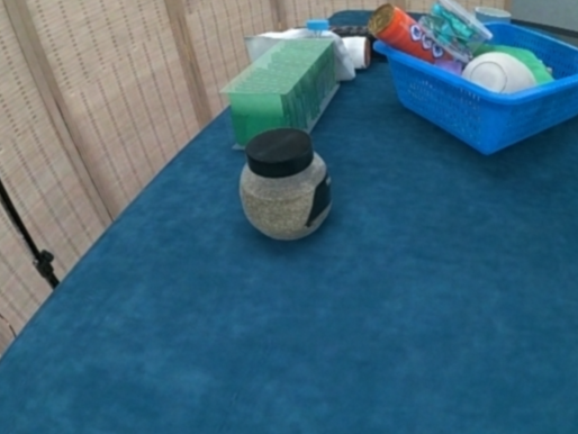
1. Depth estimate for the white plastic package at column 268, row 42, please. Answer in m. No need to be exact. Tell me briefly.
Estimated at 0.70 m.
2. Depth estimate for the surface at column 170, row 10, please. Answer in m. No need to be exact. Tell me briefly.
Estimated at 1.14 m.
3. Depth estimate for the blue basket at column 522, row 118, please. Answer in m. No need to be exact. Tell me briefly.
Estimated at 0.46 m.
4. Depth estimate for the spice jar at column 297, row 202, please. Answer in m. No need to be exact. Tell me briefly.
Estimated at 0.38 m.
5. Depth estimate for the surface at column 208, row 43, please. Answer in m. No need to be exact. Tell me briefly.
Estimated at 1.33 m.
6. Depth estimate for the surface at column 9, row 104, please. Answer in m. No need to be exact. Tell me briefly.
Estimated at 0.80 m.
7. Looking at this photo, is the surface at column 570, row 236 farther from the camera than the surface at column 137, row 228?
no
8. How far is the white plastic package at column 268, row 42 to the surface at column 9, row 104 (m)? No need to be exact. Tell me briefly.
Approximately 0.65 m.
